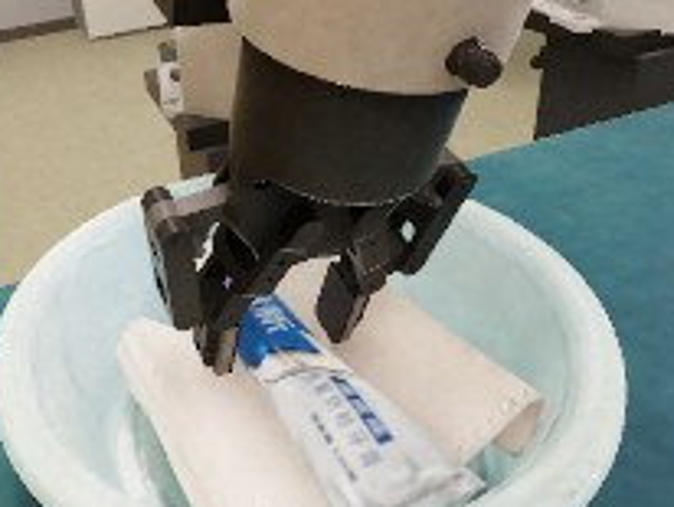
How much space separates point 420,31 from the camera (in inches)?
6.81

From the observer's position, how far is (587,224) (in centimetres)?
53.3

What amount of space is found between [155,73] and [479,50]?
657mm

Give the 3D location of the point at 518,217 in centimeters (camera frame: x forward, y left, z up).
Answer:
(54.0, -12.3, 3.2)

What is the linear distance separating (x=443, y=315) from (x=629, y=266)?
0.158m

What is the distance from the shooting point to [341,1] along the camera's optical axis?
0.168m

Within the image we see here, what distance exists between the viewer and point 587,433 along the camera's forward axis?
260 mm

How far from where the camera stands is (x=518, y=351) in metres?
0.352

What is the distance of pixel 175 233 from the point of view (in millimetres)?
225

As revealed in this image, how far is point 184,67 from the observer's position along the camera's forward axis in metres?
0.631

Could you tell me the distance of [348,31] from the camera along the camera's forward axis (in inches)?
6.79

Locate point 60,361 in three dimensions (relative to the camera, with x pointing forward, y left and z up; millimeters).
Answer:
(318, 137, -53)

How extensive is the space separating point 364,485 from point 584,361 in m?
0.094

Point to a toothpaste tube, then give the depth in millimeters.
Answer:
(381,495), 266 millimeters
